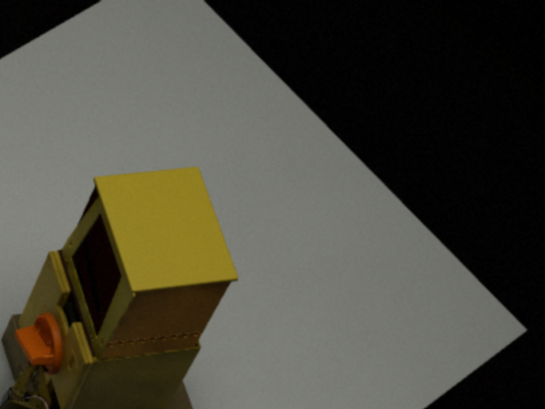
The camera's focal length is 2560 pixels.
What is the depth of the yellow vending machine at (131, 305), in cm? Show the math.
True size ≈ 25.5 cm
Endpoints: (45, 259), (198, 342)
Size in pixels = √((198 − 45)² + (342 − 259)²) = 174 px
Distance = focal length × true size / size in pixels = 2560 × 25.5 / 174 = 375.2 cm
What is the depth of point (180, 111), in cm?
428.0
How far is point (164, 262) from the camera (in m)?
3.519
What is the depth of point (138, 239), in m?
3.529
